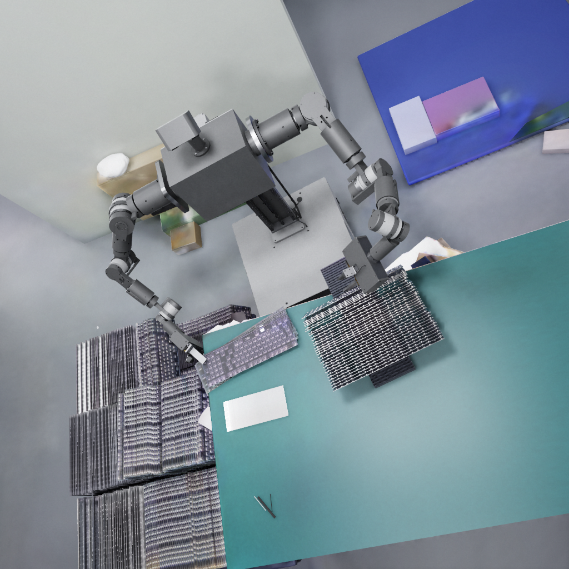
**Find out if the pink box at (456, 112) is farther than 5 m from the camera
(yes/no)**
no

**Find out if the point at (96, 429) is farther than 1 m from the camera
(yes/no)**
yes

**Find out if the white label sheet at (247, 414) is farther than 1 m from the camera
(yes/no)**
yes

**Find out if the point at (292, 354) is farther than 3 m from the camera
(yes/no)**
no

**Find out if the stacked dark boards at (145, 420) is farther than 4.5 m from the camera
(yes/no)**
no

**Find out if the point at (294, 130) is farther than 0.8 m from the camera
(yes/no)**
yes

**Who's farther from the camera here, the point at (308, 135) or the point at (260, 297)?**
point at (308, 135)

